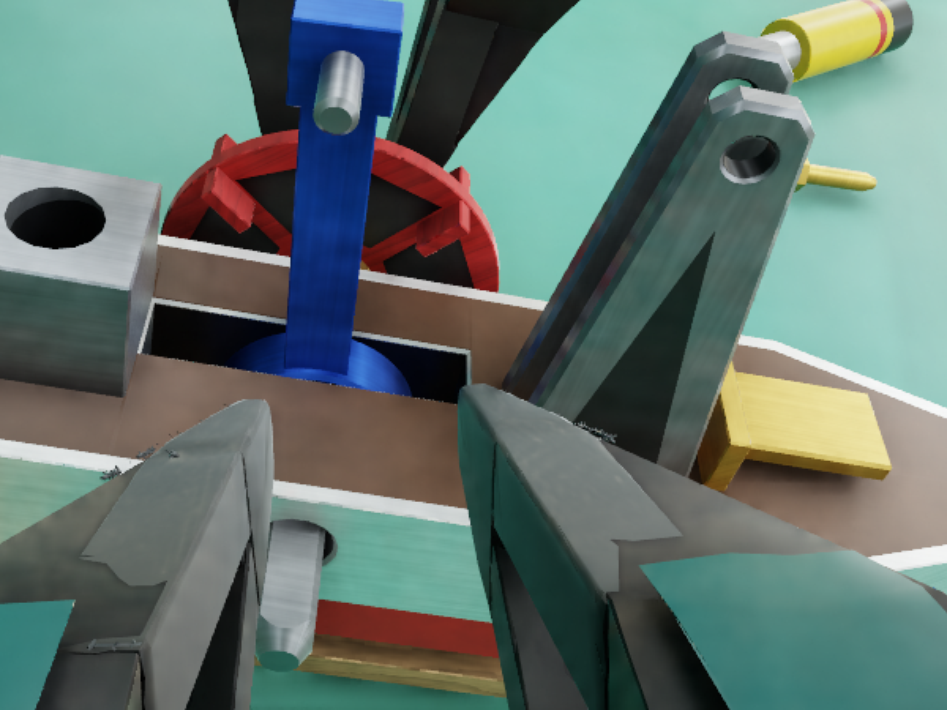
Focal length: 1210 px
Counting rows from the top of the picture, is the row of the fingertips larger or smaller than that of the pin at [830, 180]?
larger
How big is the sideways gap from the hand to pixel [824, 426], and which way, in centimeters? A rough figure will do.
right by 8 cm
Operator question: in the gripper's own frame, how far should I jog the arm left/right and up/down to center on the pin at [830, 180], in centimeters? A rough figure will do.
right by 15 cm and down by 6 cm
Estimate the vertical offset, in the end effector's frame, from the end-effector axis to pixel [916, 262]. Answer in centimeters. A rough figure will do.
down by 8 cm
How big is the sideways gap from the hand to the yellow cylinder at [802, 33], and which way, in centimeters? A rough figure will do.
right by 15 cm
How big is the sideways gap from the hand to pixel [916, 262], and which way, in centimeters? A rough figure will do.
right by 17 cm
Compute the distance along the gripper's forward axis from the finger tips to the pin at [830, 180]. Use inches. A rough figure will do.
approximately 8 in
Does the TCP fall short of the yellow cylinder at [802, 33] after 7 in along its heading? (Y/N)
Y
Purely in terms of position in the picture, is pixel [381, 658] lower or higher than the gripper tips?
lower
